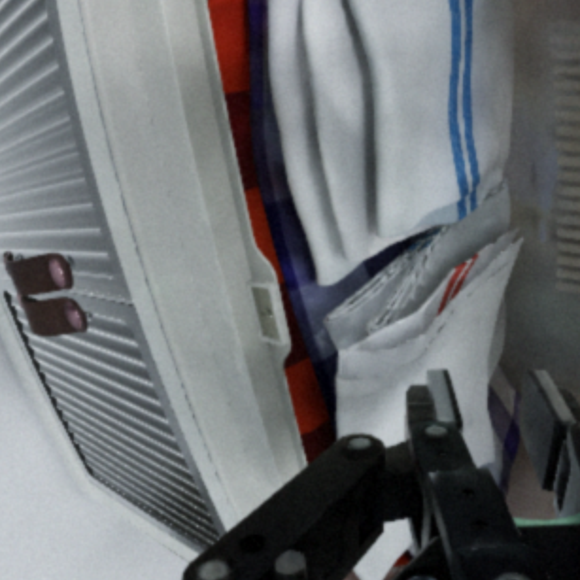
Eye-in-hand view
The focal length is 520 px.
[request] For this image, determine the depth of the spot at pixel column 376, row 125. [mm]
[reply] 166 millimetres
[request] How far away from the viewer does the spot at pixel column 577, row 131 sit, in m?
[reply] 0.319 metres
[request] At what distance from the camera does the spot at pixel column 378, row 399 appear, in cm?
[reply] 20.3 centimetres
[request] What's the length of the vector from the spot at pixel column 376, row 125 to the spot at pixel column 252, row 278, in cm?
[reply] 6.6 centimetres
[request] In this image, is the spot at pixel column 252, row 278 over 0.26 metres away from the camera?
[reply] no
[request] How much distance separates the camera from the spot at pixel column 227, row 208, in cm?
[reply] 16.4 centimetres
